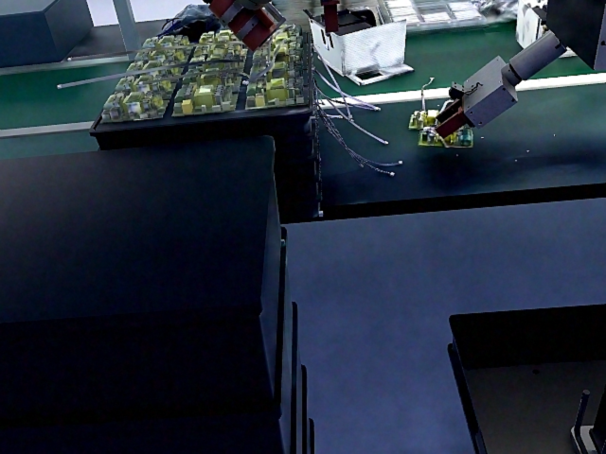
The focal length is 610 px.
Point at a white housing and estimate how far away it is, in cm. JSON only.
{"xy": [358, 37], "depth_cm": 153.4}
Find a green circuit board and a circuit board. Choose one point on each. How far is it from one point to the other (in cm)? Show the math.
Green circuit board: pixel (460, 136), depth ≈ 117.2 cm
Circuit board: pixel (276, 97), depth ≈ 101.0 cm
Gap across the image ≈ 35.2 cm
Depth gap = 117.2 − 101.0 = 16.2 cm
Total distance = √(gap across the image² + depth gap²) = √(35.2² + 16.2²) = 38.7 cm
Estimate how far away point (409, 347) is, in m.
1.770
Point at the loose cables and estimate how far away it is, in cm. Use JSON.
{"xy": [355, 105], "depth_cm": 140.9}
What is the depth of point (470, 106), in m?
1.091
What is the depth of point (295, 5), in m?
1.775
